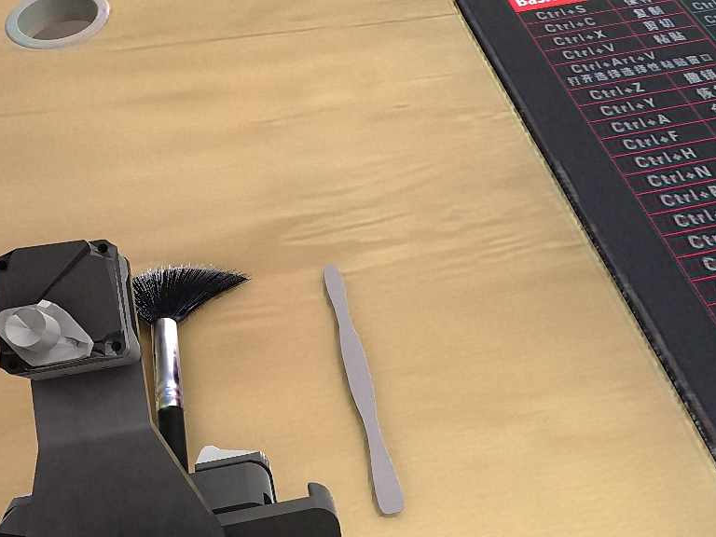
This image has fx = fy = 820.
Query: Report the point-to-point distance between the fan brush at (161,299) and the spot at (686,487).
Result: Looks like 22.0 centimetres.
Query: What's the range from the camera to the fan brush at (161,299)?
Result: 35.2 centimetres, roughly.
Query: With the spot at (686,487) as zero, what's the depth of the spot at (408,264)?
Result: By about 6.7 centimetres.
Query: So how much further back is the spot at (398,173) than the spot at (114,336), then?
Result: About 24.3 centimetres further away.
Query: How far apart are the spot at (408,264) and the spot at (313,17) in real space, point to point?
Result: Roughly 20.0 centimetres in a straight line.
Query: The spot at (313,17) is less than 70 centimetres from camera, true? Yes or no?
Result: yes
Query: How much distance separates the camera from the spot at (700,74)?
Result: Estimated at 45.4 centimetres.
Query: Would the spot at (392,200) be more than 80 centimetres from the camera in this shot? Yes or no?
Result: no
